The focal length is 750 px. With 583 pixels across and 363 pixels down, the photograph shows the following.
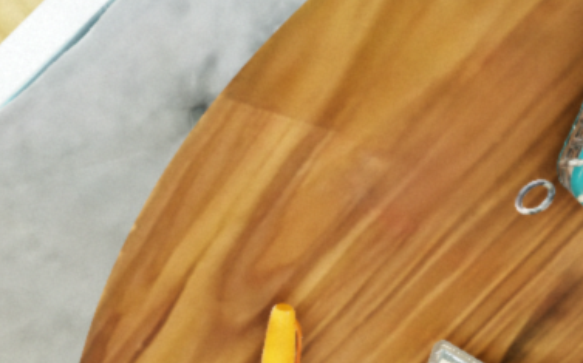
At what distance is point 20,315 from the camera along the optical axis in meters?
0.781

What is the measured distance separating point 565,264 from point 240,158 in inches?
3.97

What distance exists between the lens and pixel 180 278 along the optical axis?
0.225 meters

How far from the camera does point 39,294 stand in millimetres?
774

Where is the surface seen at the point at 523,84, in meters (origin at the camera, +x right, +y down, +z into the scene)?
(0.063, -0.026, 0.202)

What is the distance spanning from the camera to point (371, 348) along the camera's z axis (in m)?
0.230

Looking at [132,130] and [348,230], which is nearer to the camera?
[348,230]

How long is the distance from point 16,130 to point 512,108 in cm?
61.4

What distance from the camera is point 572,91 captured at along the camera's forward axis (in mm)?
202

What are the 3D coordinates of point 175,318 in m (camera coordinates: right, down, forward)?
(-0.036, 0.042, 0.229)

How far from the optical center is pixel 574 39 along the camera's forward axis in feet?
0.648

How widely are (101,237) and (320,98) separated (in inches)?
23.25

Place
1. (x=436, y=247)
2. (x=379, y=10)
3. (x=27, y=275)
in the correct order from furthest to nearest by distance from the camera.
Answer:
1. (x=27, y=275)
2. (x=436, y=247)
3. (x=379, y=10)

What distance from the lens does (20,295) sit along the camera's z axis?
0.775 meters

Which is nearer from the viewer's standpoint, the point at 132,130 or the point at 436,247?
the point at 436,247

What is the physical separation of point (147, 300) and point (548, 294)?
0.122 meters

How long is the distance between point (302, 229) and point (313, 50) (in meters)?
0.052

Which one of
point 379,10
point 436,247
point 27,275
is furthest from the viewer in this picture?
point 27,275

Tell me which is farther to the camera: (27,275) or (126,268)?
(27,275)

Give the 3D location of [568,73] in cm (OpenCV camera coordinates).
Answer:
(7.4, -2.9, 20.0)

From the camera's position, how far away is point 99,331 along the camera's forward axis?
0.232 meters

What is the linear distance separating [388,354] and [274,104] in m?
0.086

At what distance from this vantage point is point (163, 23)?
69.2cm
